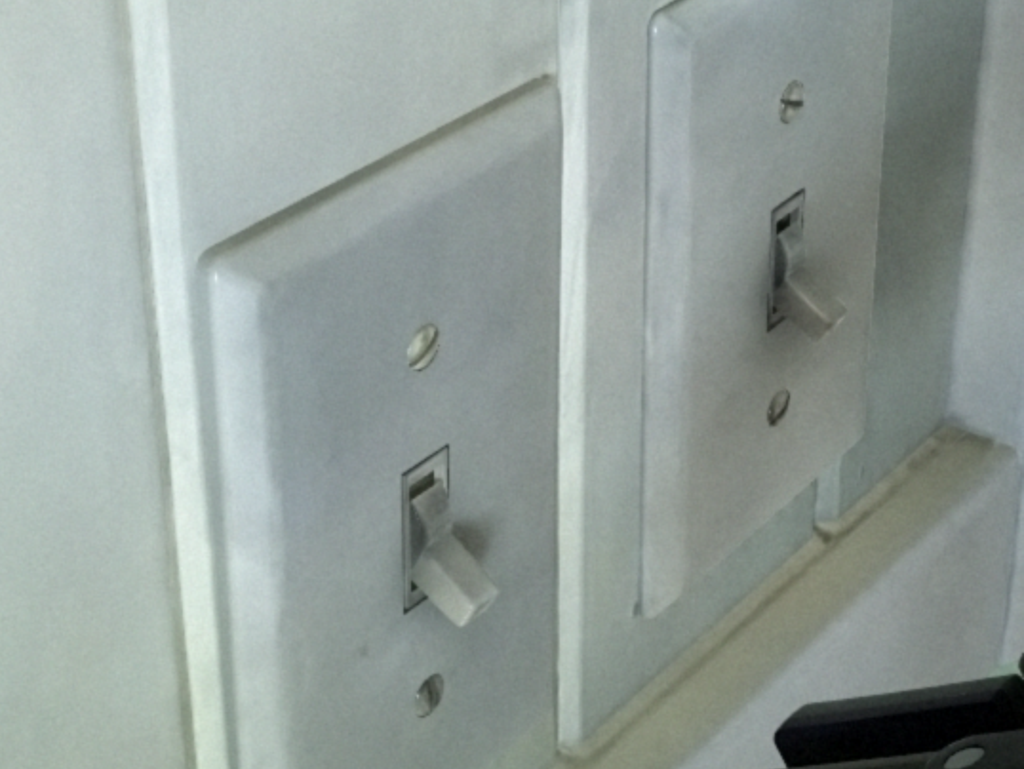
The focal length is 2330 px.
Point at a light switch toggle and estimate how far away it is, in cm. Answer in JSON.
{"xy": [431, 512], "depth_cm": 33.0}
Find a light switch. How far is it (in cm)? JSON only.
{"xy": [728, 429], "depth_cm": 40.1}
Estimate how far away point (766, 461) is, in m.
0.417
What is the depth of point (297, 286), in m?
0.294
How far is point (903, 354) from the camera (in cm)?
46.1
